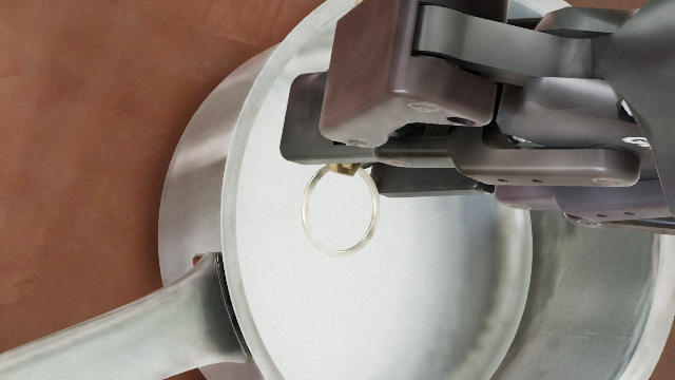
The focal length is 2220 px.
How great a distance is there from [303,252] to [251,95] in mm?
101

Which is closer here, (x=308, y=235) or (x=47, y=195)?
(x=308, y=235)

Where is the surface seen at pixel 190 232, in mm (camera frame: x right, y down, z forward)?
(-43, 12, 647)

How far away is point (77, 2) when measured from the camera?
26.85 inches

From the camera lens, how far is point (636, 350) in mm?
670

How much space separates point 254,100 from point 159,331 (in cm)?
6.9

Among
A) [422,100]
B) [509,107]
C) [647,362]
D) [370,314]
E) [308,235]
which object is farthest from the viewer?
[370,314]

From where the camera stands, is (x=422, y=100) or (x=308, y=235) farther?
(x=308, y=235)

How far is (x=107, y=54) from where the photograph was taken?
685 mm

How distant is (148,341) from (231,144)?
0.194 ft

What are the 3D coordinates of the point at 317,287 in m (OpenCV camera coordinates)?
(-0.006, 0.031, 0.705)

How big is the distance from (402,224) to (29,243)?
0.411 feet

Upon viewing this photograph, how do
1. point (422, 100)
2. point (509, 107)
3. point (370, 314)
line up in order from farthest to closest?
point (370, 314)
point (509, 107)
point (422, 100)

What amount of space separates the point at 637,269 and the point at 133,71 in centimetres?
16.7

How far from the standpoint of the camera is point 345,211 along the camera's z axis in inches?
28.02

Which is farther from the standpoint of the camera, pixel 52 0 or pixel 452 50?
pixel 52 0

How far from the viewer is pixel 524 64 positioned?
1.420ft

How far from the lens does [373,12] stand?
44.9 cm

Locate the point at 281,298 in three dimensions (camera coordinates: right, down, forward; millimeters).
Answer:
(-18, 34, 699)

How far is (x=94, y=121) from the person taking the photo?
26.84 inches

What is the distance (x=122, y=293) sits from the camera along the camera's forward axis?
682 mm

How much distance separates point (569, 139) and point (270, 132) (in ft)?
0.84

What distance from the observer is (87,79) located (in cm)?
68.2
